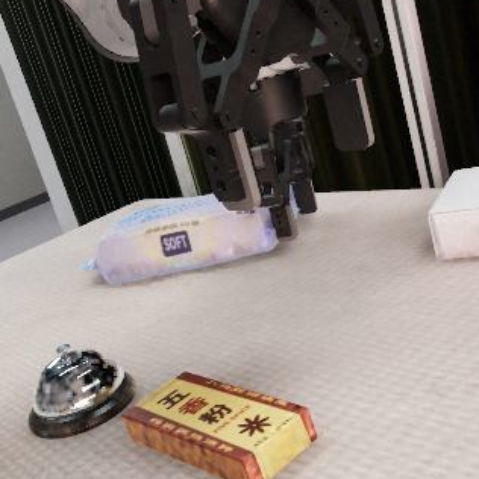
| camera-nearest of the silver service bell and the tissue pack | the silver service bell |
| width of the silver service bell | 2.4in |
